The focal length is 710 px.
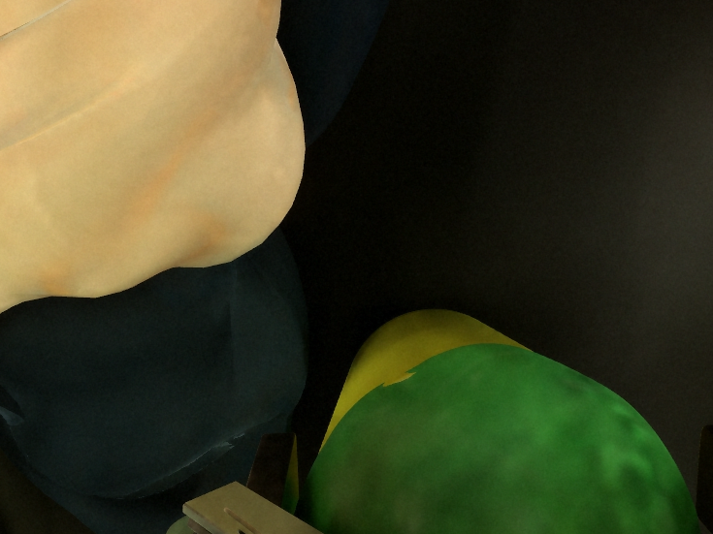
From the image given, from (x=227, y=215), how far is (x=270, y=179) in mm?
11

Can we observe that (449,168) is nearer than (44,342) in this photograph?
No

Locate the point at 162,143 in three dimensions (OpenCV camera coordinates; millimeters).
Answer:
(-36, -23, 132)

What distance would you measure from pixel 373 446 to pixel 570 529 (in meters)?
0.034

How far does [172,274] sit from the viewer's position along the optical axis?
18.0 centimetres

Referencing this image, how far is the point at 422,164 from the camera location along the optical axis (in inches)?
8.56

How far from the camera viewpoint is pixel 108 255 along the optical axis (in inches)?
5.42

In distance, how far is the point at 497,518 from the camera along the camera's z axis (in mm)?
110

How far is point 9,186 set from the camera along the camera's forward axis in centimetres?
12.4

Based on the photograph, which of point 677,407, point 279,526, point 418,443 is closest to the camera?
point 279,526

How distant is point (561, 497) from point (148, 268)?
0.088 meters

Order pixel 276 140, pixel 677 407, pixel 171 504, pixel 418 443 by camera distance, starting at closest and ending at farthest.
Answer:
1. pixel 418 443
2. pixel 276 140
3. pixel 171 504
4. pixel 677 407

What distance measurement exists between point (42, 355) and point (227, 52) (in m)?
0.112

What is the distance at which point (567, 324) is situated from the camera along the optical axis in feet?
0.752

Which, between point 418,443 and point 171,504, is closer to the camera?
point 418,443

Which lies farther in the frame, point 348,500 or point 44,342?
point 44,342

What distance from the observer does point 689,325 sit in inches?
9.08

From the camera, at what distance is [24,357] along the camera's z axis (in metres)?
0.199

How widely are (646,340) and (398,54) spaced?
12.0cm

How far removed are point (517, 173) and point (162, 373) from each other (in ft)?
0.396

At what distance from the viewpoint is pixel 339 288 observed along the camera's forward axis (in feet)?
0.736

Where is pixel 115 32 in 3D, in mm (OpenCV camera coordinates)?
(-42, -41, 125)

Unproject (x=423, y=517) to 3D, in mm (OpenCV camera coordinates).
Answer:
(11, 39, 112)
